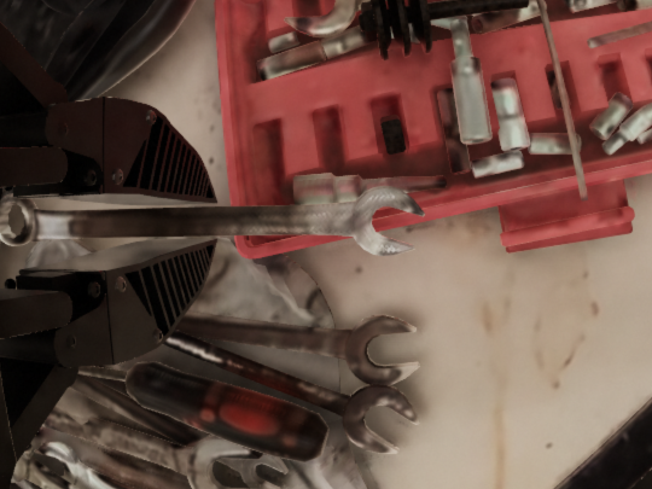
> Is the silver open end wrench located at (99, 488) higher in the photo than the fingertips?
No
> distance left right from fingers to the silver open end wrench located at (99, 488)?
Left: 0.070 meters
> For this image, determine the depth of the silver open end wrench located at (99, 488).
0.229 meters
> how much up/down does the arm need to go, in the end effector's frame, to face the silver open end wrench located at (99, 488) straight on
Down: 0.122 meters
